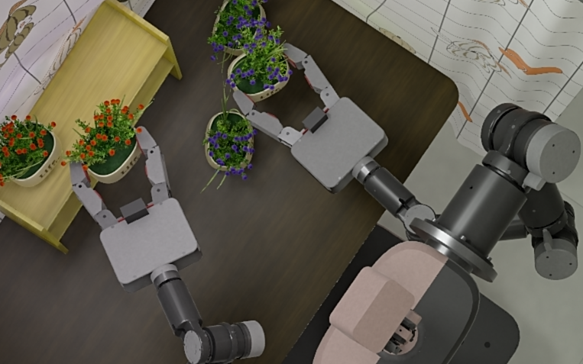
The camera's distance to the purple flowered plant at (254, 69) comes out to 4.06 m.
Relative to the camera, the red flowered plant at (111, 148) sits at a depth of 3.80 m.
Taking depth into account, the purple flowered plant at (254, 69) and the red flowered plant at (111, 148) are 0.39 m apart.
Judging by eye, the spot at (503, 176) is 3.67 m from the camera.
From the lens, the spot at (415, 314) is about 3.46 m away.
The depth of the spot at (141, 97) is 4.16 m.
